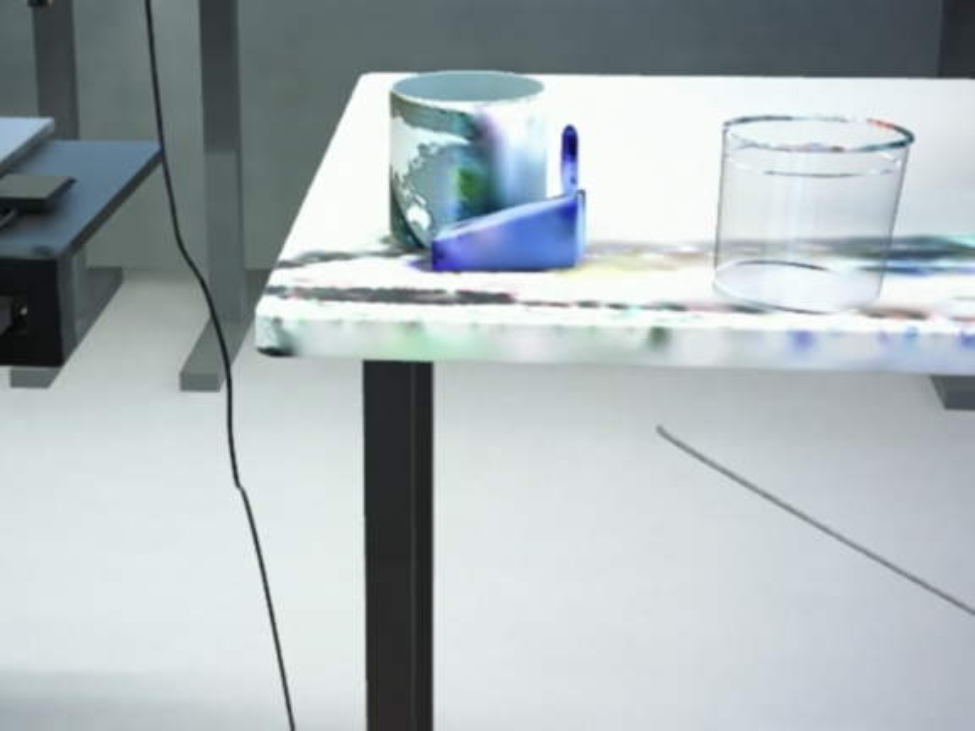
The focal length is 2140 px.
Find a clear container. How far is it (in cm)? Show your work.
Location: (821, 205)
Endpoints: (717, 208), (895, 218)
Size in the image = √((895 - 717)² + (218 - 208)²) = 178 px
Real size ≈ 10.8 cm
Depth = focal length · real size / size in the image = 2140 · 10.8 / 178 = 129.8 cm
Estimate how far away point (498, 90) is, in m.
1.51
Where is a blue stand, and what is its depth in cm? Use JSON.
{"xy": [520, 246], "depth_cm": 139.7}
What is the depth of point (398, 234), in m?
1.47
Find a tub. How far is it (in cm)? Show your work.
Location: (493, 117)
Endpoints: (389, 160), (548, 160)
Size in the image = 548 - 389 = 159 px
Real size ≈ 10.8 cm
Depth = focal length · real size / size in the image = 2140 · 10.8 / 159 = 145.4 cm
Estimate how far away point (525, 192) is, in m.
1.44
